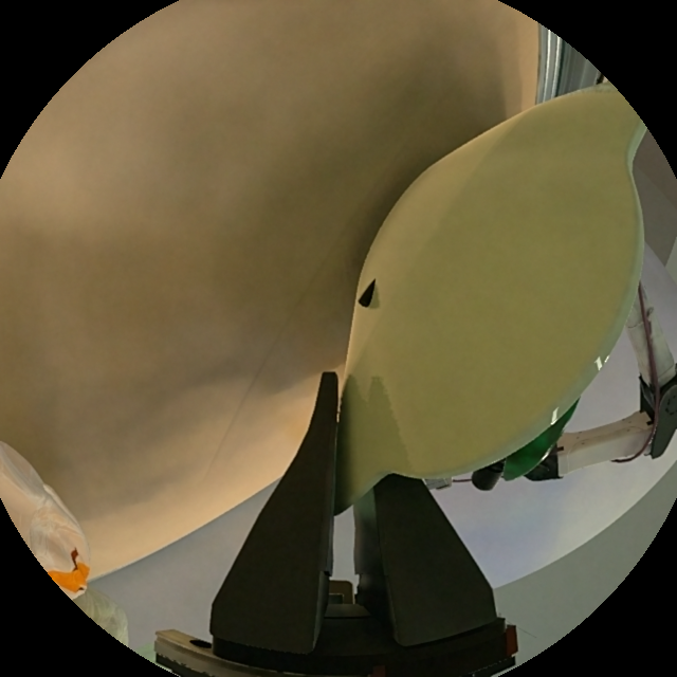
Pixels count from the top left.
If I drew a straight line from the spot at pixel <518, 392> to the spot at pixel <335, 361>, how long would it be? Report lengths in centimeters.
Around 16.6 cm.
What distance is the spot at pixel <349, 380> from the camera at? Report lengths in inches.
Around 2.8 in.
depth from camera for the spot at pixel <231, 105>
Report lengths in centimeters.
Around 3.0 cm.
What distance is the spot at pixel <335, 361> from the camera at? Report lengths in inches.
Around 7.2 in.
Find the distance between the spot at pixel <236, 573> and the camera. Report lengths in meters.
Around 0.033 m.
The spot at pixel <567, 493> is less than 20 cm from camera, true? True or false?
False.
